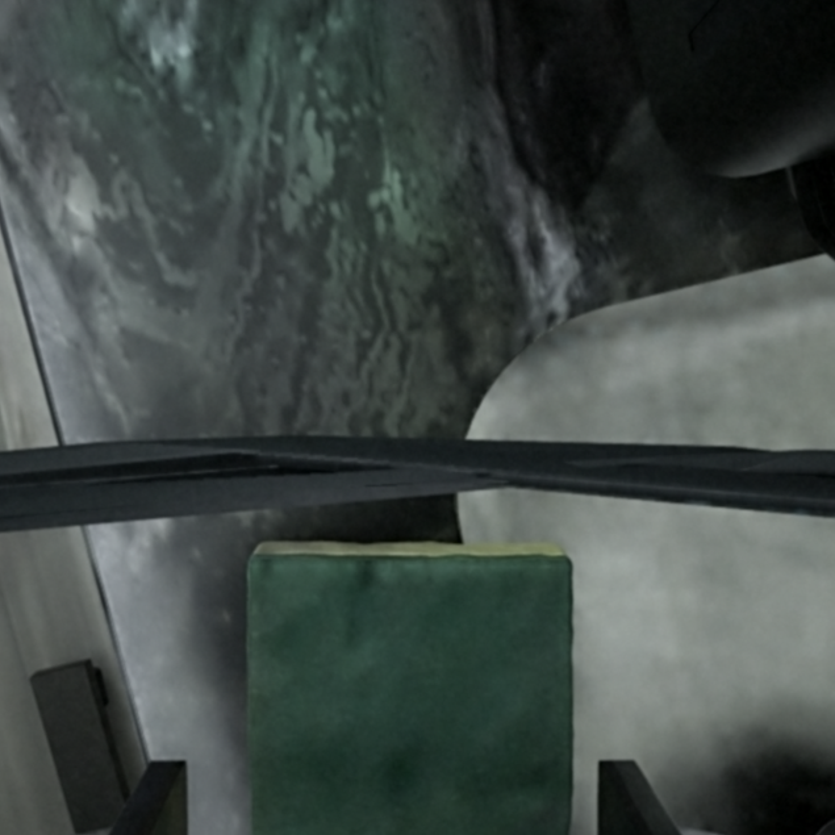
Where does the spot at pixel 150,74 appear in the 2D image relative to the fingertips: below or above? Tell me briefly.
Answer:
The spot at pixel 150,74 appears above the fingertips in the 2D image.
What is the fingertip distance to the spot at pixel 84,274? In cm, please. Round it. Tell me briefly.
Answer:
Something like 13 cm.
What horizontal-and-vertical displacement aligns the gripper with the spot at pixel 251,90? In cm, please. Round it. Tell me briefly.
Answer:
The move is 3 cm left and 15 cm up.
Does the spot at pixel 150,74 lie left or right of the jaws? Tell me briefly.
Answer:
Left, no doubt.
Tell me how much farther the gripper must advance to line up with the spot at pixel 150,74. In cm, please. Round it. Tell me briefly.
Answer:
Around 1 cm to go.
